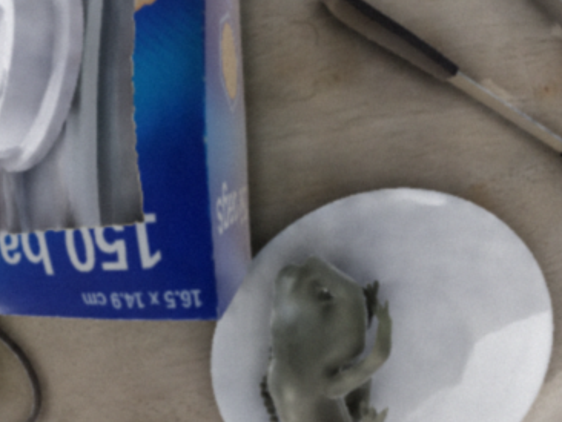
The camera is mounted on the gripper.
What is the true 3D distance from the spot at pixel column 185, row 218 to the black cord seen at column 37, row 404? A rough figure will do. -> 8 in
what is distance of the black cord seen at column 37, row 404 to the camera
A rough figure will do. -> 8 in
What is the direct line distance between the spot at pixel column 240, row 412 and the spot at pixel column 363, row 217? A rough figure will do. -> 5 in
